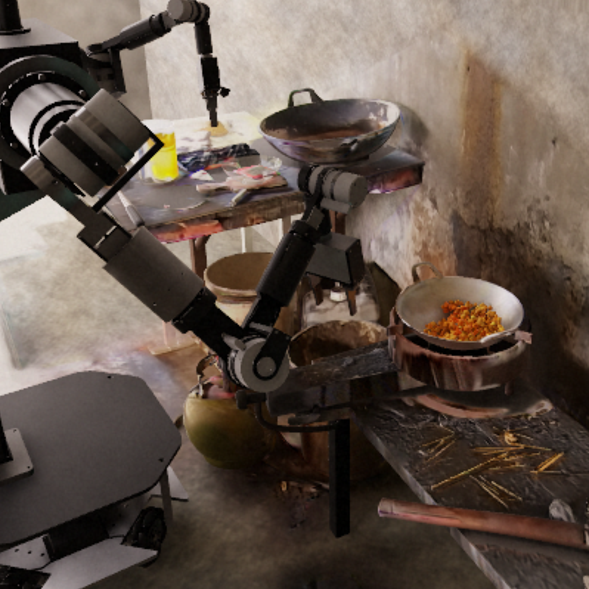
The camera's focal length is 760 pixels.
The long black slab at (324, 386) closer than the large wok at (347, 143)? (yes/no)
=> yes
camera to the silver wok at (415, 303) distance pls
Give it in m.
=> approx. 1.69 meters
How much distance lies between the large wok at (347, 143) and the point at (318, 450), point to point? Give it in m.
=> approx. 0.85 meters
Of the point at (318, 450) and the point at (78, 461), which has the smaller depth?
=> the point at (78, 461)
